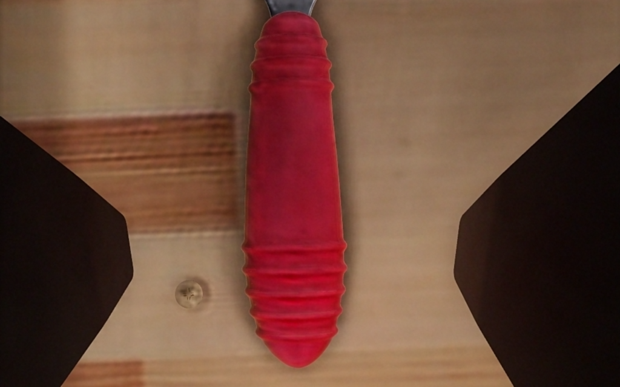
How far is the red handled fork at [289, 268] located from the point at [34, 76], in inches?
3.3

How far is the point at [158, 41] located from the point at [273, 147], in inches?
1.8

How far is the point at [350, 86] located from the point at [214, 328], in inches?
2.7

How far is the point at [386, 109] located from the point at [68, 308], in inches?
3.5

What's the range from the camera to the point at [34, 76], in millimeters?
130

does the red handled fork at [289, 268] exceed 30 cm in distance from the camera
nope

